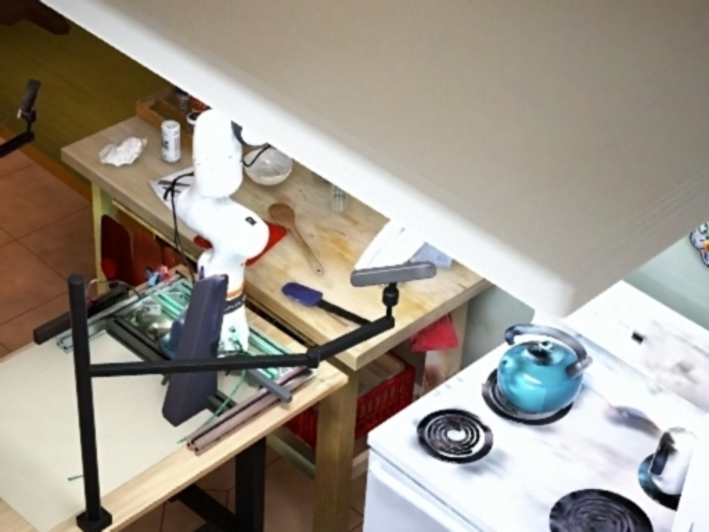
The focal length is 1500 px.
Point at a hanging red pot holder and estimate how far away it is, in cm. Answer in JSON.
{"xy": [441, 340], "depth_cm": 386.9}
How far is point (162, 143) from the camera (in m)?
4.228
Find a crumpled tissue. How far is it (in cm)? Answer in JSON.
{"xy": [117, 153], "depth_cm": 422.1}
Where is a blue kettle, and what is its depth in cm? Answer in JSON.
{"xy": [521, 392], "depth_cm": 346.1}
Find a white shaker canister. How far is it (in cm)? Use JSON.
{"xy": [169, 135], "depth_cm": 419.5}
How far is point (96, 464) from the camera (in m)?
3.099
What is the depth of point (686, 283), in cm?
350.3
